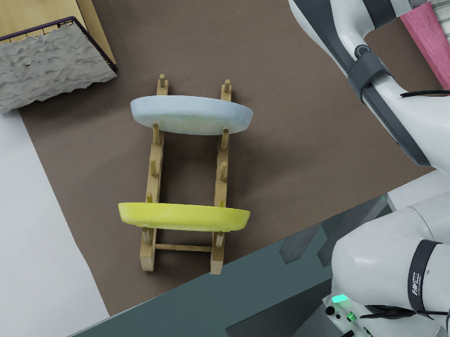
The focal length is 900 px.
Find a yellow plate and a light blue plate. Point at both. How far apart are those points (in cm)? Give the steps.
Yellow plate: at (179, 214), depth ≈ 116.8 cm
Light blue plate: at (184, 118), depth ≈ 128.0 cm
Difference across the image ≈ 13.2 cm
Depth difference = 128.0 - 116.8 = 11.2 cm
Straight-line distance = √(difference across the image² + depth difference²) = √(13.2² + 11.2²) = 17.3 cm
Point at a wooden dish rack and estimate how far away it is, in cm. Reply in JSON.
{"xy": [216, 260], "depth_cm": 130.3}
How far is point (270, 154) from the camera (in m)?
1.48
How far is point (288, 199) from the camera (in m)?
1.46
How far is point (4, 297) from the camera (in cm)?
134.8
